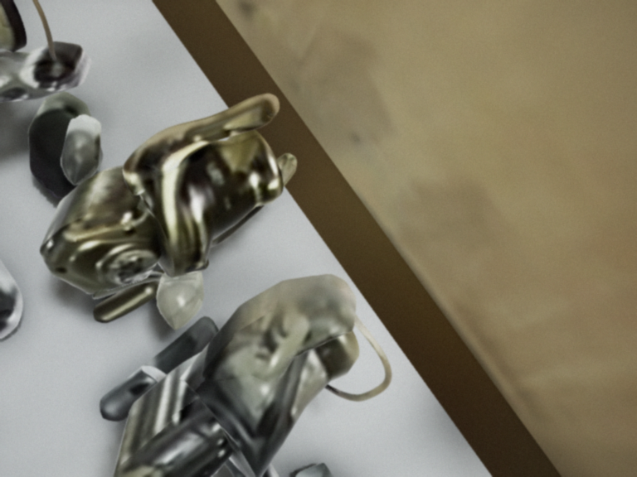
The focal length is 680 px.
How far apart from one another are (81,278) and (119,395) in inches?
2.75

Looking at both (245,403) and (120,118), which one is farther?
(120,118)

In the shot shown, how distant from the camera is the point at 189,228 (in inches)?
8.74

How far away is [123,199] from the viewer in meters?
0.222

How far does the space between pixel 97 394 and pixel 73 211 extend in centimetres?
9.6

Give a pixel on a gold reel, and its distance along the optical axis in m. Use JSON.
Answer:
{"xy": [195, 194], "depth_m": 0.225}

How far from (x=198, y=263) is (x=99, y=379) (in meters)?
0.089

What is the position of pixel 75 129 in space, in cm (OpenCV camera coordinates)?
(-9.0, -4.0, 24.9)

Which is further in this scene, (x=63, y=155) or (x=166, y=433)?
(x=63, y=155)

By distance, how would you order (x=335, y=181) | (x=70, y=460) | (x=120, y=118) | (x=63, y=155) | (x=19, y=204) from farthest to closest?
(x=335, y=181) → (x=120, y=118) → (x=19, y=204) → (x=70, y=460) → (x=63, y=155)

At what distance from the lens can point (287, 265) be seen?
323mm

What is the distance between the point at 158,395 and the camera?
0.214 metres

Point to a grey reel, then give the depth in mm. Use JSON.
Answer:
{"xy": [204, 407], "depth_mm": 203}

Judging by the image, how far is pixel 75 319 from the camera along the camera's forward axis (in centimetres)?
28.8

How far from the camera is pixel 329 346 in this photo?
219mm

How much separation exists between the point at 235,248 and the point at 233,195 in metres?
0.086

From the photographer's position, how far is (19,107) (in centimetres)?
30.5

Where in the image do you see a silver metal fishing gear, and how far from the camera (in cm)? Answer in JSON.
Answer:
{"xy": [16, 83], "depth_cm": 23.3}

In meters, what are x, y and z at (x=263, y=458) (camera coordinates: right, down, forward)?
(-0.017, 0.066, 0.204)

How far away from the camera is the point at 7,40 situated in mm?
227
